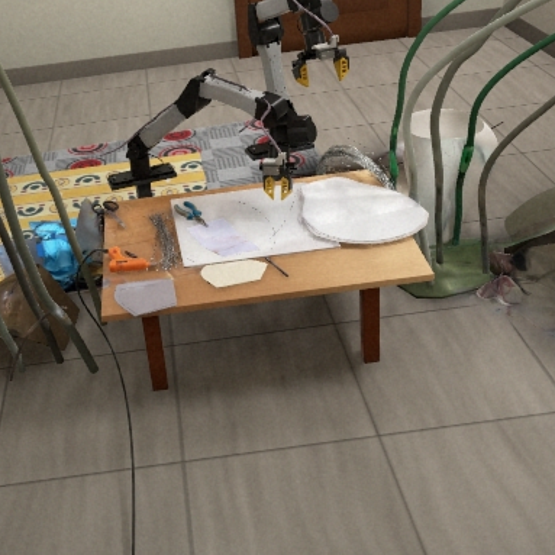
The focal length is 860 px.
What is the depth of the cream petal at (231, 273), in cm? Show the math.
Actual size ≈ 15.7 cm
Edges: (201, 278), (265, 269)
Size in the image = √((265 - 201)² + (278 - 269)²) = 65 px
Depth = focal length · actual size / size in the image = 860 · 15.7 / 65 = 207.7 cm
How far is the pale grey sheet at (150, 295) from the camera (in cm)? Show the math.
Actual size ≈ 14.5 cm
Edges: (116, 302), (175, 290)
Size in the image = √((175 - 116)² + (302 - 290)²) = 60 px
Depth = focal length · actual size / size in the image = 860 · 14.5 / 60 = 207.8 cm
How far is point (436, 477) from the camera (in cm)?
185.9
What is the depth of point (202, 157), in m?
3.492
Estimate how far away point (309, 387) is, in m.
2.170
